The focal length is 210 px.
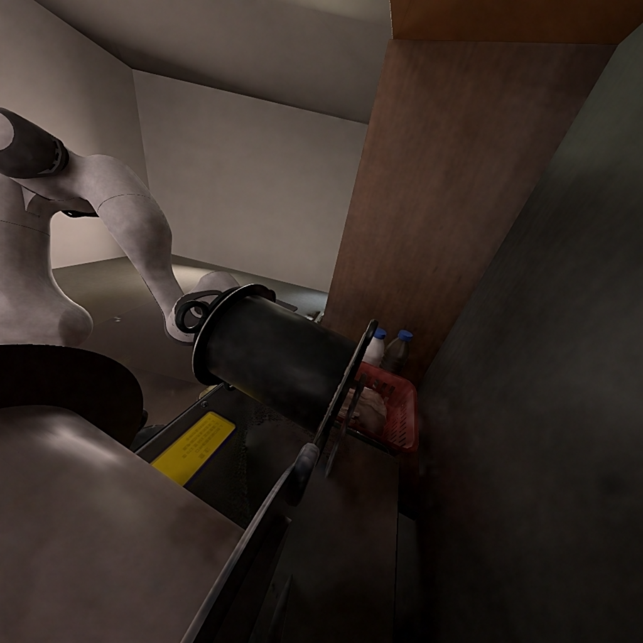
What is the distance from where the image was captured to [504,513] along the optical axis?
187mm

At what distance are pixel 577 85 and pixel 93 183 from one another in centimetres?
81.4

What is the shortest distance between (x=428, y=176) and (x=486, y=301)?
0.259 metres

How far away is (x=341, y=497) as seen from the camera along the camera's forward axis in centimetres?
20.5

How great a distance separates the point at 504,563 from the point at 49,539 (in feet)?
0.956

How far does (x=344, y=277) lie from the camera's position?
1.725 ft

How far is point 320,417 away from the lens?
0.577 feet

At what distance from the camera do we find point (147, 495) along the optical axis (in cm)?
8.2

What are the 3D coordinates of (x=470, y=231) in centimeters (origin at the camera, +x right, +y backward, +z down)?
(28.9, -40.1, -17.5)

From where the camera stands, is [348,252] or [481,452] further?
[348,252]

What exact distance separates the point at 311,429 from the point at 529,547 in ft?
0.611

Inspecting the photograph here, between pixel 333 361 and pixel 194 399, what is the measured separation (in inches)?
72.37

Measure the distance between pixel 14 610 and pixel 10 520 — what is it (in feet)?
0.082

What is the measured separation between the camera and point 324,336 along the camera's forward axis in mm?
203

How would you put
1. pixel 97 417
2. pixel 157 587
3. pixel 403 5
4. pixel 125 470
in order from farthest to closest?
1. pixel 403 5
2. pixel 97 417
3. pixel 125 470
4. pixel 157 587

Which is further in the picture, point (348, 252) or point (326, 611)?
point (348, 252)

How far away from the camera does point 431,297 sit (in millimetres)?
469

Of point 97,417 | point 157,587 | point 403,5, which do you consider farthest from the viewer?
point 403,5

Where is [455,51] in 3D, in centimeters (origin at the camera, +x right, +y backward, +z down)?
(21.2, -32.6, -42.7)

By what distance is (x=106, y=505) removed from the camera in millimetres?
73

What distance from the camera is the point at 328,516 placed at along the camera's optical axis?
189 mm

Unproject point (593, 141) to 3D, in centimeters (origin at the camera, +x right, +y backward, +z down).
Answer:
(33.4, -25.3, -22.1)

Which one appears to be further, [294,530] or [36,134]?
[36,134]
